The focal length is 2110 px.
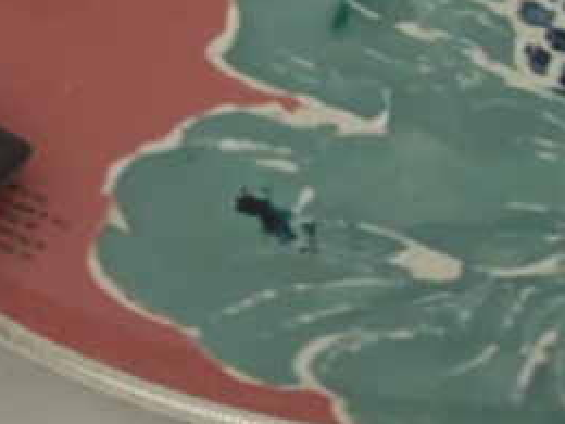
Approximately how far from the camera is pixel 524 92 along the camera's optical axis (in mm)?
359

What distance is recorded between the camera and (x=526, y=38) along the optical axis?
36.8 centimetres

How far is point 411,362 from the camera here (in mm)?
309

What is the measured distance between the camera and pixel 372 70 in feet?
1.166

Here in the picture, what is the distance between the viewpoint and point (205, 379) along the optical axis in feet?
0.957

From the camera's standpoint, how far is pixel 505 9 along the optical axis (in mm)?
371

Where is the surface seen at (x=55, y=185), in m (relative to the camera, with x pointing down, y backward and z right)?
(-0.004, -0.323, -0.035)

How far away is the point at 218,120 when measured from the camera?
0.342 m

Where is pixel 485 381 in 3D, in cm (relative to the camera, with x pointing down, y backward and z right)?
(2.5, -30.6, 2.9)

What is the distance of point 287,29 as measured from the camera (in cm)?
35.8

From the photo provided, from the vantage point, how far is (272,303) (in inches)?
12.41
